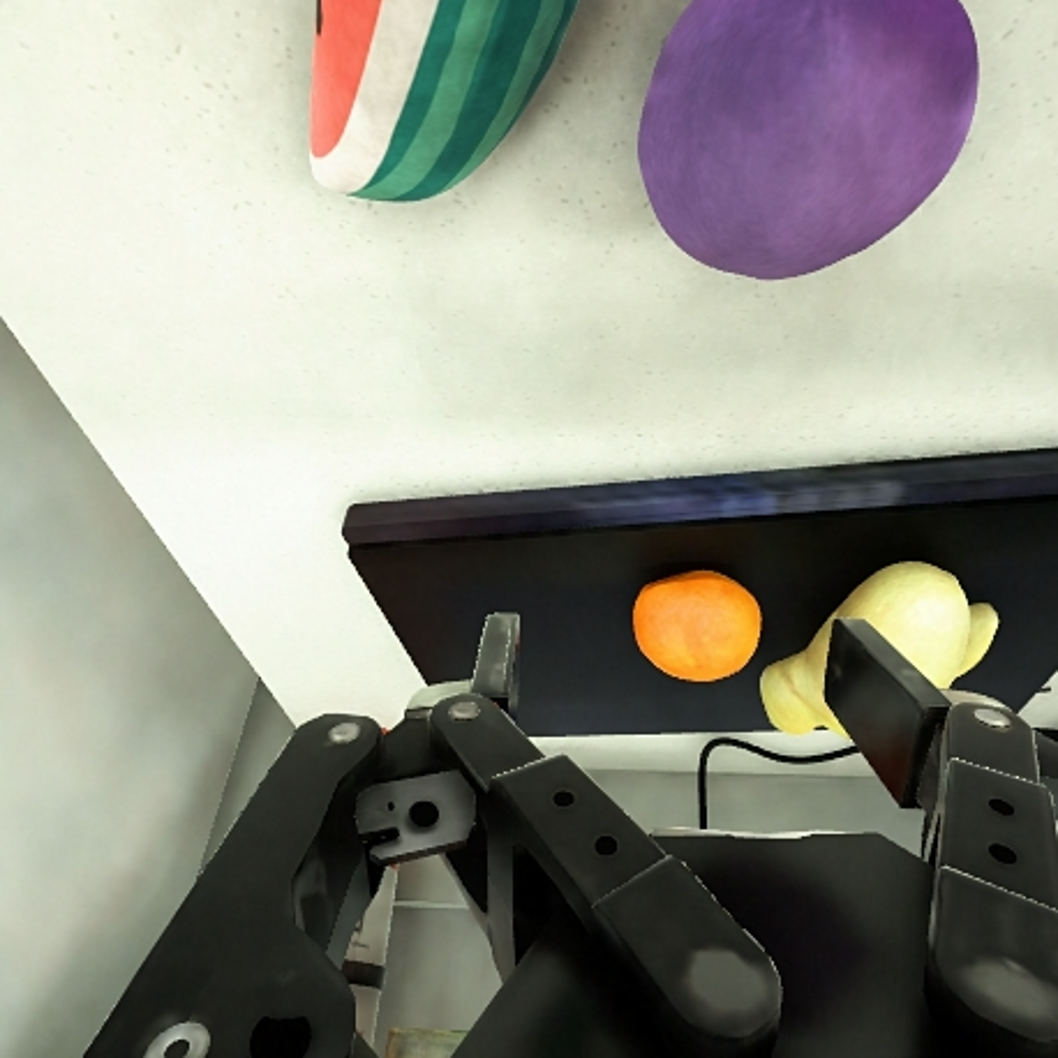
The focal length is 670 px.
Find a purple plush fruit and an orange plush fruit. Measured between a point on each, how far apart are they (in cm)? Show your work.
Purple plush fruit: at (772, 84), depth ≈ 12.2 cm
Orange plush fruit: at (708, 608), depth ≈ 27.7 cm
Gap across the image ≈ 12.3 cm
Depth gap = 27.7 - 12.2 = 15.5 cm
Total distance = sqrt(gap across the image^2 + depth gap^2) = sqrt(12.3^2 + 15.5^2) = 19.8 cm
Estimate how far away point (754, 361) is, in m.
0.242
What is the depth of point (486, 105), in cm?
14.8
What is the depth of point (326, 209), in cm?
20.5
